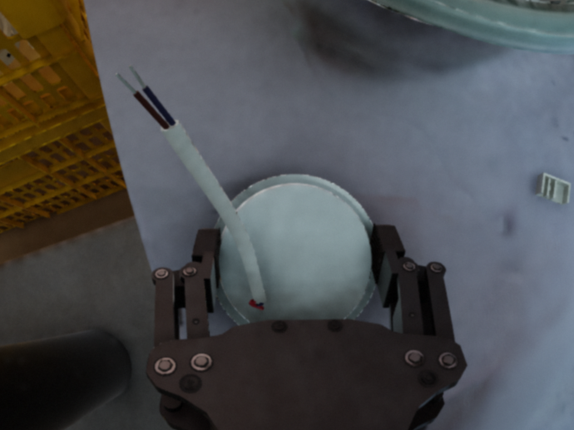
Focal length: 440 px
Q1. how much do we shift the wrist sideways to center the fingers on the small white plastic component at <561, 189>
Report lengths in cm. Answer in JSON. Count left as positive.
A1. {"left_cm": -15.3}

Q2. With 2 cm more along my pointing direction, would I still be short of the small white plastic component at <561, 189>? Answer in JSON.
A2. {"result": true}

